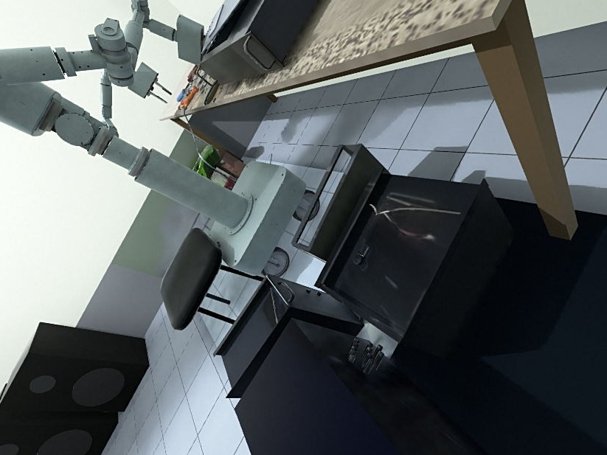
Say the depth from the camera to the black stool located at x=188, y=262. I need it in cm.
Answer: about 147.5 cm
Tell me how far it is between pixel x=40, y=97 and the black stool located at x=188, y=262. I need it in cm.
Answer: about 87.9 cm
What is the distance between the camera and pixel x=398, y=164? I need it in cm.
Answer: about 133.6 cm
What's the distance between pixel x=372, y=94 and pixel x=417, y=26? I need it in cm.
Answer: about 143.9 cm
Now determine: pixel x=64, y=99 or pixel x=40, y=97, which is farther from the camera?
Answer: pixel x=64, y=99
